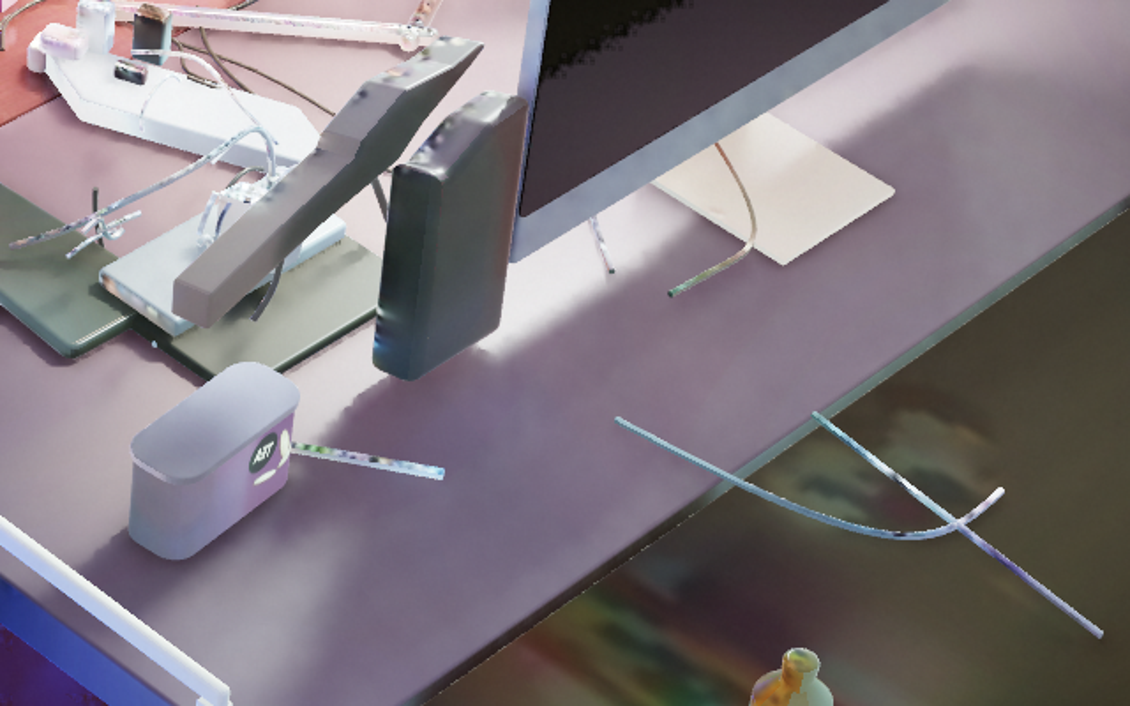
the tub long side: 0.5 feet.
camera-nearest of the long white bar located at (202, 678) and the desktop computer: The long white bar.
